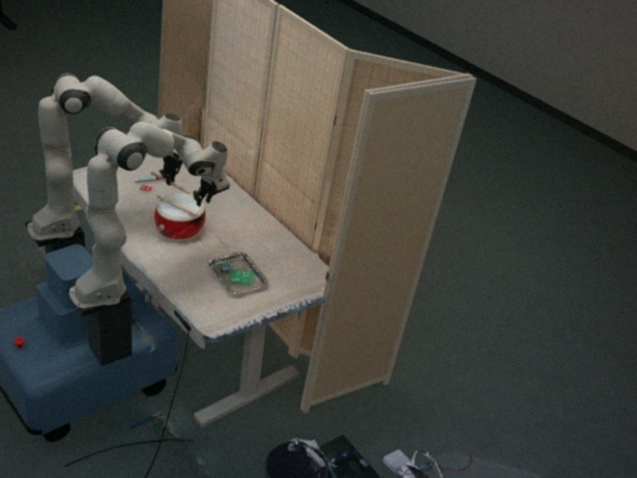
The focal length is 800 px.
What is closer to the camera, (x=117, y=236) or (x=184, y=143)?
(x=117, y=236)

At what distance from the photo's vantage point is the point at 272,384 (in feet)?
12.971

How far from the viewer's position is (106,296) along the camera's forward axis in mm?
3237

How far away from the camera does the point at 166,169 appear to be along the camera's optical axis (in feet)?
11.820

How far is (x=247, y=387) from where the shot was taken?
381.6cm

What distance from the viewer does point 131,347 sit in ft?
11.400

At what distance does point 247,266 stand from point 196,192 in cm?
41.1

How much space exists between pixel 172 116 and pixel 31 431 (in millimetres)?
1475

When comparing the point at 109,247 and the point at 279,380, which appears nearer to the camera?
the point at 109,247

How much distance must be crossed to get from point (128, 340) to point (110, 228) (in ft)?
2.098

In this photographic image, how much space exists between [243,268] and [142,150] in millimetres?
836

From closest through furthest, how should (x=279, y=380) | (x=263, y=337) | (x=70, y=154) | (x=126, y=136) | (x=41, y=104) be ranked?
(x=126, y=136) < (x=41, y=104) < (x=70, y=154) < (x=263, y=337) < (x=279, y=380)

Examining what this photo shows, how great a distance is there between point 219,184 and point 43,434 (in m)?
1.350

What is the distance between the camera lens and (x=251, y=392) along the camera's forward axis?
12.664 ft

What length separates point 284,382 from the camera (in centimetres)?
399.3

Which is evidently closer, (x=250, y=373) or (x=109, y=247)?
(x=109, y=247)

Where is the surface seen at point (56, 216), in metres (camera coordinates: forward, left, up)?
(3.504, 1.146, 0.100)

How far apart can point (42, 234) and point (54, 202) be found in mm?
159

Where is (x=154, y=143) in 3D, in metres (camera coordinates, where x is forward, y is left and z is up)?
(3.004, 0.615, 0.357)

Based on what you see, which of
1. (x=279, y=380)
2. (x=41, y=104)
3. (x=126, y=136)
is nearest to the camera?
(x=126, y=136)

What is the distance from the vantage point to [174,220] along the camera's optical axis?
3581mm

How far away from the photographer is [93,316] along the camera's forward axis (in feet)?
10.946

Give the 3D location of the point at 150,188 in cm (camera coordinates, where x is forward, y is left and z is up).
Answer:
(395.4, 83.0, 24.8)
